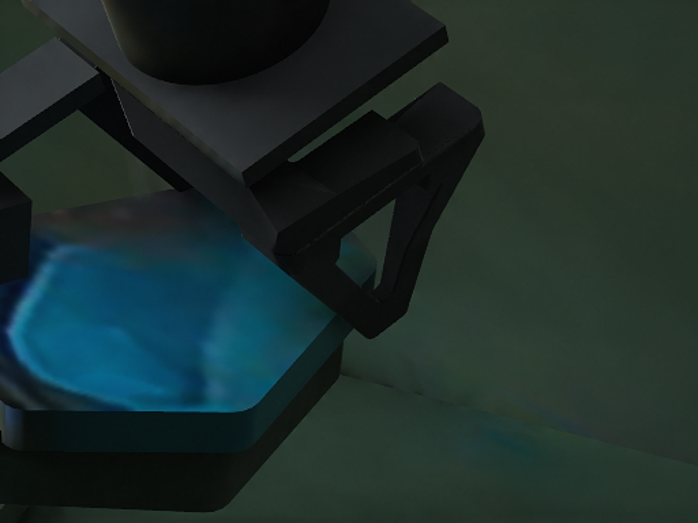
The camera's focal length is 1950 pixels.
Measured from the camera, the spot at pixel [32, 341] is 0.520 m away.
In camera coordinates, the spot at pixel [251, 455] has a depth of 0.532 m.
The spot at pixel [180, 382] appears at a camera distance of 0.510 m.
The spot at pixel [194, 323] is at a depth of 0.530 m.
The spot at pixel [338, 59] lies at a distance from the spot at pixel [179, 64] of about 0.039 m.
